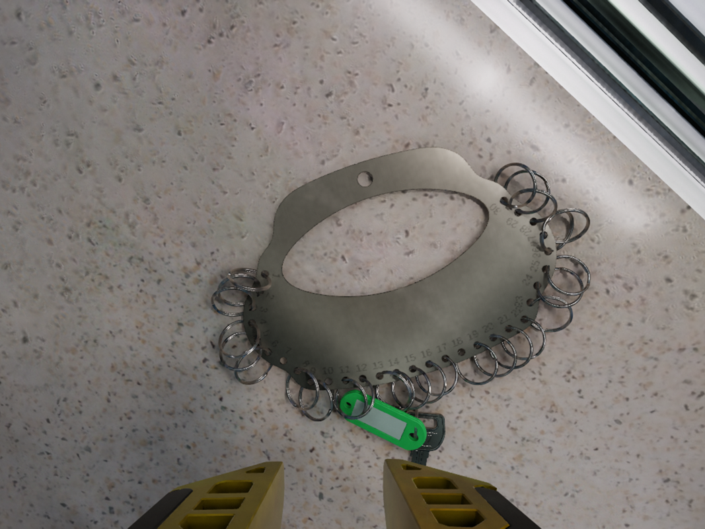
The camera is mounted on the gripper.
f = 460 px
Relative to the camera, the metal plate at (435,320) sits at a depth of 0.248m.
Relative to the camera, the green key tag at (374,422) sits at a depth of 0.252m.
Relative to the camera, the point at (332,426) sits at a depth of 0.261m.
Relative to the camera, the point at (584,230) sits at a depth of 0.241m.
Relative to the camera, the point at (616,84) sits at a depth of 0.264m.
Relative to the camera, the point at (200,312) sits at a depth of 0.249m.
The 3D distance between the point at (616,84) and the metal plate at (435,320) comes to 0.168m.
Measured from the camera, the point at (418,328) is 0.249m away.
